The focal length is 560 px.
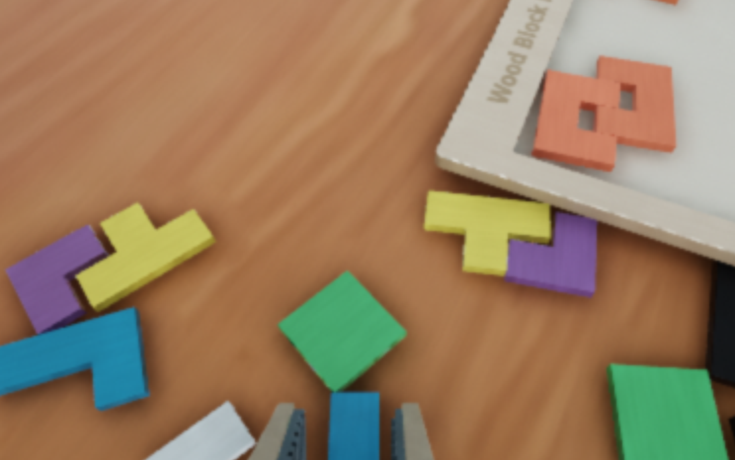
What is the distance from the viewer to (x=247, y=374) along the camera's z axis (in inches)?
7.09

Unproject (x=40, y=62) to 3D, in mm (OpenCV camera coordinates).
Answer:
(-146, -75, 257)

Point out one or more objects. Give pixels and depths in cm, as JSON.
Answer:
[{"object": "light wooden puzzle tray", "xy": [730, 190], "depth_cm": 20.2}, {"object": "green square block", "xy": [358, 330], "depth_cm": 18.1}, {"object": "orange block", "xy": [556, 121], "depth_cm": 21.6}]

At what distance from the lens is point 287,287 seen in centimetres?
19.5

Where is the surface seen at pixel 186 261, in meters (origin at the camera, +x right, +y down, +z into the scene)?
(-0.064, 0.011, 0.202)

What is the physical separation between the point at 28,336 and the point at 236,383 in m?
0.072

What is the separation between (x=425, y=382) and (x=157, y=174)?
0.429ft

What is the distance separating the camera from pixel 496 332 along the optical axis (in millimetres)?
184

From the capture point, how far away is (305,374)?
0.179 metres

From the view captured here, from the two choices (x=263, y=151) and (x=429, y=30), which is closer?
(x=263, y=151)

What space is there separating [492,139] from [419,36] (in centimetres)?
7.7

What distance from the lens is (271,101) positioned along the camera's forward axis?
0.241 metres

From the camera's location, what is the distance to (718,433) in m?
0.161

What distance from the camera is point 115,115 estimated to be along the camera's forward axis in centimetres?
23.9

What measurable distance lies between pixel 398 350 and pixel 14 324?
5.05 inches

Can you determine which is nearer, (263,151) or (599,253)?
(599,253)

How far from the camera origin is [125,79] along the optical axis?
0.819ft

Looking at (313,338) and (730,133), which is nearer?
(313,338)
